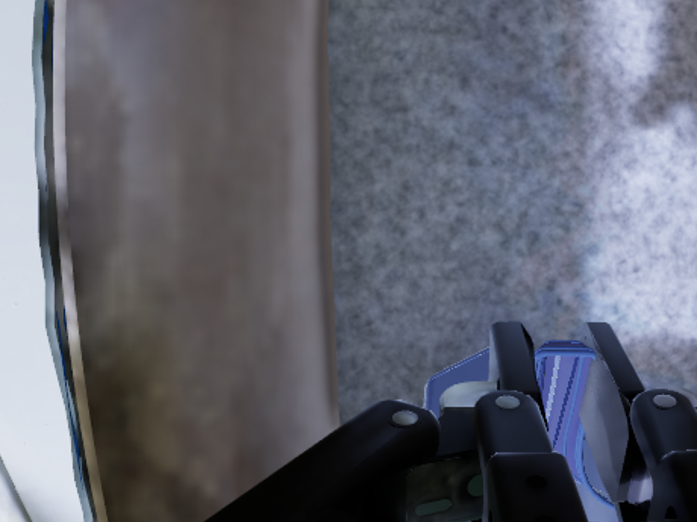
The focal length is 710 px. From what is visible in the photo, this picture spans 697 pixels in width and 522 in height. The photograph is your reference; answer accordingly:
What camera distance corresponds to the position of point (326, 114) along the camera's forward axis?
0.28 meters

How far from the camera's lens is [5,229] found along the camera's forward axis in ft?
1.14

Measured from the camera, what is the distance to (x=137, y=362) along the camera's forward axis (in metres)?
0.11

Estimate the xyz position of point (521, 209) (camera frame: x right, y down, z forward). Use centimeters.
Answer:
(6.5, -2.0, 26.3)

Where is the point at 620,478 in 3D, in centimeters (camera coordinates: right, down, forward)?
(5.1, 4.0, 12.1)

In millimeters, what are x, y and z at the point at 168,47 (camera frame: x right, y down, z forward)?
(-31, -37, 117)

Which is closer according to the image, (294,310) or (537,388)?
(537,388)

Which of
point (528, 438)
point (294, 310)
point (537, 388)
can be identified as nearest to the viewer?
point (528, 438)

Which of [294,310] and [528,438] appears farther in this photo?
[294,310]

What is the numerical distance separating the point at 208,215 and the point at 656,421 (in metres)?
0.09

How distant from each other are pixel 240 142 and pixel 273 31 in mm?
48

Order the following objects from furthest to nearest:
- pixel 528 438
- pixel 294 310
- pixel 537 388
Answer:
pixel 294 310, pixel 537 388, pixel 528 438

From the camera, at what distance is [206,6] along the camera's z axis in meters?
0.13

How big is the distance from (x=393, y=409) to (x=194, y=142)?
0.204 ft

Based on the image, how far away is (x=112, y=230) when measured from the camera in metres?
0.10

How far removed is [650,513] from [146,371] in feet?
0.28

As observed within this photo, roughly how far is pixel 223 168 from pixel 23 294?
25.2 centimetres

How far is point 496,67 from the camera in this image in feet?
0.83

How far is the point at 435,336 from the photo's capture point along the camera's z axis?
277 millimetres

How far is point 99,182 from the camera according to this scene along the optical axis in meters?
0.09

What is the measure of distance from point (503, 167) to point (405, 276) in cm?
5.6

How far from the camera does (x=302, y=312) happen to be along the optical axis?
24.1 cm
